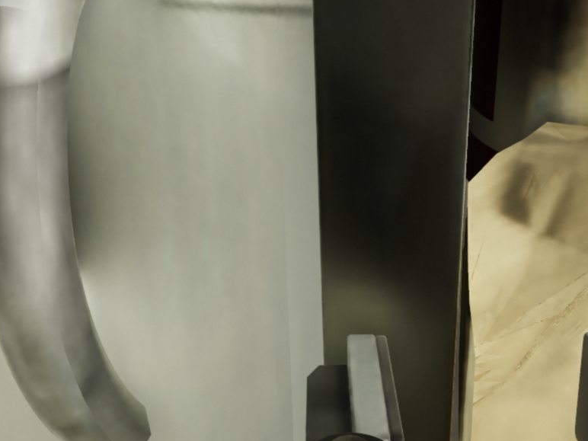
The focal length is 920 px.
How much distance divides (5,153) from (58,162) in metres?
0.011

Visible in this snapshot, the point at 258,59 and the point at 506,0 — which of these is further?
the point at 506,0

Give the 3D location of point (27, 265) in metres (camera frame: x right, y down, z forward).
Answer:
(-0.056, 0.009, 0.195)

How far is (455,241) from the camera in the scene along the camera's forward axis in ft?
0.588

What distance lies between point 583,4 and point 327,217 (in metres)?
0.146

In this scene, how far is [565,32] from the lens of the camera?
28.8cm

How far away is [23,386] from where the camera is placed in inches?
8.64

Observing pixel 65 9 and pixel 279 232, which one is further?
pixel 279 232

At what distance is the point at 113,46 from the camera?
225 mm

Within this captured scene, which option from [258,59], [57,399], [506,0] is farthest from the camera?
[506,0]

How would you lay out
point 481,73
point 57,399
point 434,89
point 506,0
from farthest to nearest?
1. point 481,73
2. point 506,0
3. point 57,399
4. point 434,89

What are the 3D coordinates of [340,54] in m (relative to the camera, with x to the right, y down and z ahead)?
(0.008, -0.030, 0.164)

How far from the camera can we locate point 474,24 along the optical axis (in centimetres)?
32.4

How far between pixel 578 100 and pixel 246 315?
12.7 centimetres

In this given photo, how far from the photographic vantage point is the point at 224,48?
0.771ft

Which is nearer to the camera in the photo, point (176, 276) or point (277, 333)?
point (176, 276)

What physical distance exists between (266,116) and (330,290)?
76mm

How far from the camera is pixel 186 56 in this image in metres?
0.232

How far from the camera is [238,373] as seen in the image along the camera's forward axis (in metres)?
0.286

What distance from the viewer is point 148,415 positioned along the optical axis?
284mm

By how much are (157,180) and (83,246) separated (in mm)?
28

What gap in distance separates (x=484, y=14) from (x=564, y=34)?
1.34 inches

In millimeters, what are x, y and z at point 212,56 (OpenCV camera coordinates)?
(-21, -42, 235)
